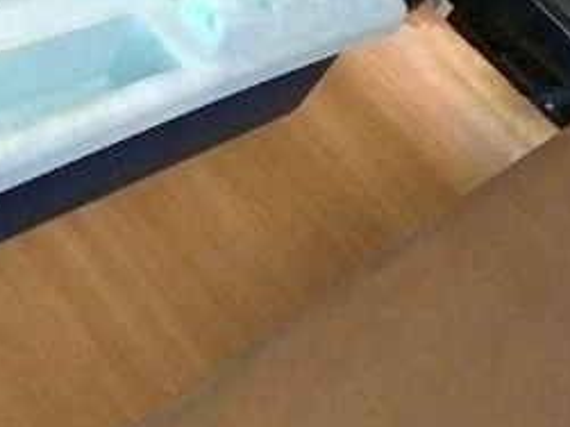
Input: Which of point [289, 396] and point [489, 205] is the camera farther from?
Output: point [489, 205]
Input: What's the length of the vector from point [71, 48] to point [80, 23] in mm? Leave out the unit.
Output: 11
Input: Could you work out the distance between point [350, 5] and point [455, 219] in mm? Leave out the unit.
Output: 132
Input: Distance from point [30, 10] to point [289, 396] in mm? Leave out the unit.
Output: 172
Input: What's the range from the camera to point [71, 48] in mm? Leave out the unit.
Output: 321
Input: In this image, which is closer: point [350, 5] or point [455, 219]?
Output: point [455, 219]
